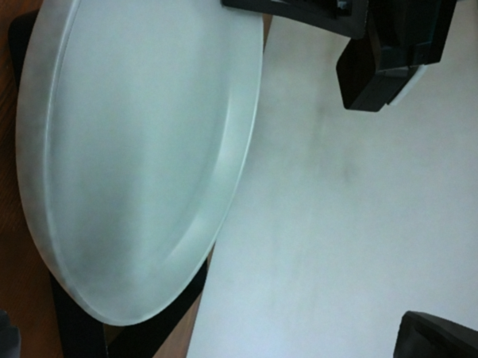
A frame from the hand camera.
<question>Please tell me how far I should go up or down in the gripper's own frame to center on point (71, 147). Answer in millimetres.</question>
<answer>up 10 millimetres</answer>
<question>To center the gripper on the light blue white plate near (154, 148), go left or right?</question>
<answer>left</answer>
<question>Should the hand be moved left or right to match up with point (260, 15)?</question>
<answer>right</answer>
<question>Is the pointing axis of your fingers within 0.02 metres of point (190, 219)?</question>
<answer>no</answer>
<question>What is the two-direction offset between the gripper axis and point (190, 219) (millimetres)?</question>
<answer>left 17 millimetres, then down 58 millimetres</answer>
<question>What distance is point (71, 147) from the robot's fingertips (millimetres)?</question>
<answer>108 millimetres</answer>
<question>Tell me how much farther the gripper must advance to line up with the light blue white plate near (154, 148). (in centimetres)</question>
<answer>14.8 centimetres</answer>
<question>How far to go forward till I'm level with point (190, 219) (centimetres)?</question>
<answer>19.0 centimetres</answer>
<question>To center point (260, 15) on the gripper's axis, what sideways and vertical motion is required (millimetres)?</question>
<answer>right 23 millimetres, then up 58 millimetres</answer>
